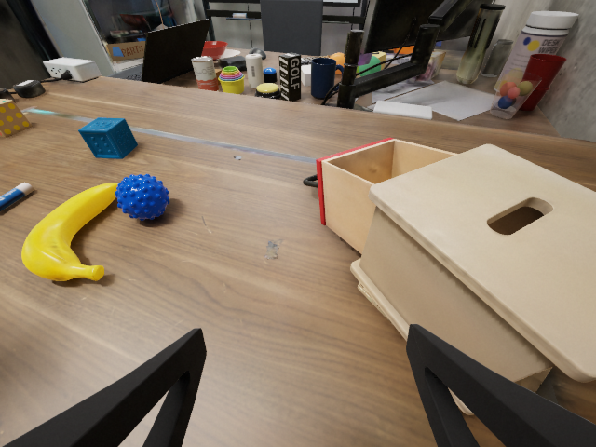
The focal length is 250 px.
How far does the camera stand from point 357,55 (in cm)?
59.4

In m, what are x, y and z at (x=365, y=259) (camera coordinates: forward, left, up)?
(0.250, -0.067, -0.036)

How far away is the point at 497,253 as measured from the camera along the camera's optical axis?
5.91 inches

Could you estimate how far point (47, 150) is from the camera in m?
0.49

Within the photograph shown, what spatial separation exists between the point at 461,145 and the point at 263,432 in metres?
0.55

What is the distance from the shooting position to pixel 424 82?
3.006 feet

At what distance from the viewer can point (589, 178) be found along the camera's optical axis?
1.345ft

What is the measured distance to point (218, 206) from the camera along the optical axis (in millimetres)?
368

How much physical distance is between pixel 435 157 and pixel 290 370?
0.26 meters

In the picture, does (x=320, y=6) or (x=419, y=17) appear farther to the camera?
(x=320, y=6)

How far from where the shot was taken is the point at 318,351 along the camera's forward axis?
8.95 inches

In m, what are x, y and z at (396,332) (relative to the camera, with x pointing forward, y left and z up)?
(0.238, -0.093, -0.104)

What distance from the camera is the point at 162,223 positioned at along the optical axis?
13.52 inches

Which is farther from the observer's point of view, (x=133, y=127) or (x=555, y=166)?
(x=133, y=127)

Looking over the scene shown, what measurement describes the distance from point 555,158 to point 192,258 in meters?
0.63

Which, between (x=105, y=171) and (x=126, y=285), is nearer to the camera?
(x=126, y=285)

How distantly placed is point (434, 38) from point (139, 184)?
2.547ft
